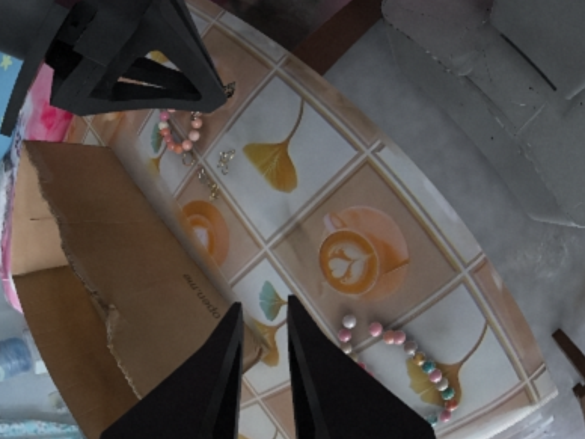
Q: Is the pink bead bracelet at [162, 125] more in the foreground than the multicolour bead bracelet at [427, 364]? Answer yes or no.
A: no
Q: Can you tell if the wooden stool at [560, 341] is more than 30 cm away from the camera? Answer yes or no.
A: yes
Q: Estimate the true distance between the wooden stool at [560, 341] and the pink bead bracelet at [162, 125]. Reply in plain English.
A: Straight-line distance, the wooden stool at [560, 341] to the pink bead bracelet at [162, 125]: 84.3 cm.
Q: between the blue cylinder at [8, 353] and point [569, 139] which is further from camera
Answer in a sentence.
A: Between the blue cylinder at [8, 353] and point [569, 139], the object deeper in the scene is the blue cylinder at [8, 353].
